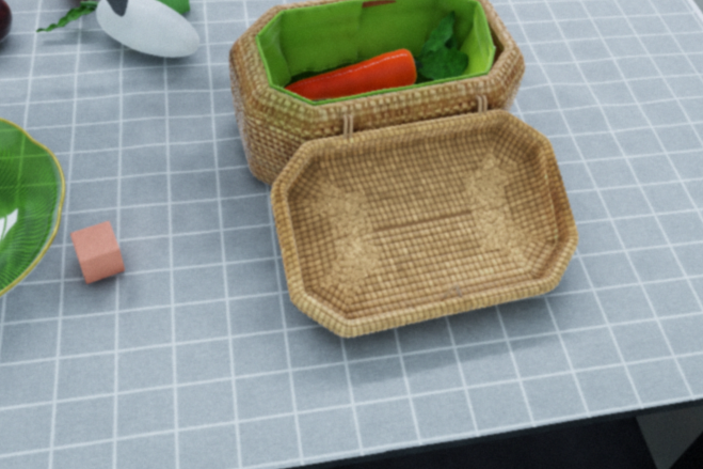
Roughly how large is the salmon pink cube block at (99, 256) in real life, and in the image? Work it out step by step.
Actual size: about 4.8 cm
Edges: (89, 226), (106, 277)
Size in pixels = sqrt((106 - 89)^2 + (277 - 226)^2) = 54 px
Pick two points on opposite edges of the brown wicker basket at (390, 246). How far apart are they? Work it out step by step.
Actual size: about 23.5 cm
Edges: (271, 192), (514, 116)
Size in pixels = sqrt((514 - 271)^2 + (192 - 116)^2) = 255 px
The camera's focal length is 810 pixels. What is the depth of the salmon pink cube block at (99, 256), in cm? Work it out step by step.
Depth = focal length * actual size / size in pixels = 810 * 4.8 / 54 = 72.0 cm
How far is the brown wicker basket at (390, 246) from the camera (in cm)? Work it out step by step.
Depth = focal length * actual size / size in pixels = 810 * 23.5 / 255 = 74.6 cm
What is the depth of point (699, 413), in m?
1.260
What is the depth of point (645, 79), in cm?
95.7
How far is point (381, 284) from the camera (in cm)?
71.2
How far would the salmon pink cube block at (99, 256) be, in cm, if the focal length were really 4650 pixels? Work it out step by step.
Depth = focal length * actual size / size in pixels = 4650 * 4.8 / 54 = 413.3 cm
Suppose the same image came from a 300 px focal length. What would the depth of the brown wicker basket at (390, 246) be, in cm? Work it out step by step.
Depth = focal length * actual size / size in pixels = 300 * 23.5 / 255 = 27.6 cm
